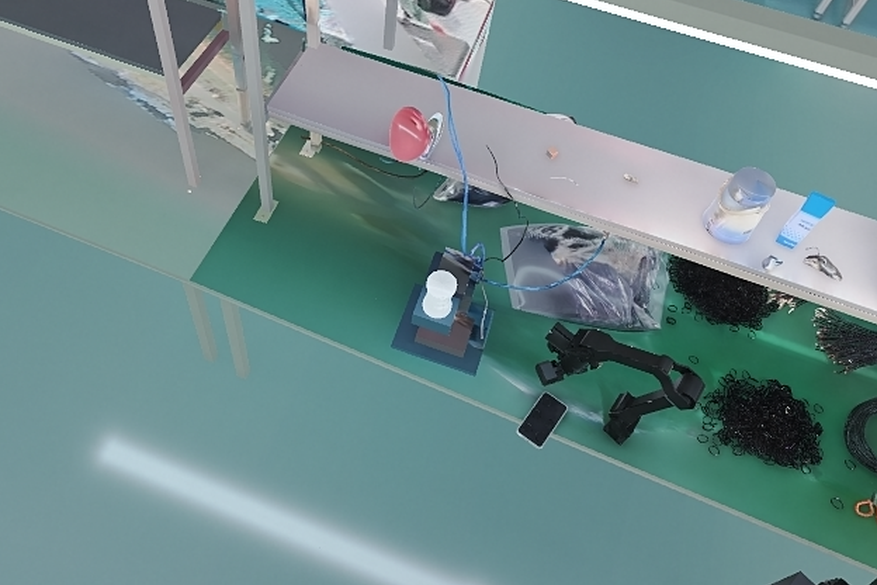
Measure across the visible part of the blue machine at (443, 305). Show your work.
Real span ≈ 26.1 cm
Endpoints: (410, 294), (491, 322)
Apparent span = √((491 − 410)² + (322 − 294)²) = 86 px
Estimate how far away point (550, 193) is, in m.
2.018
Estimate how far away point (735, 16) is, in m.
1.072
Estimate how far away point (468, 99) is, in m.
2.208
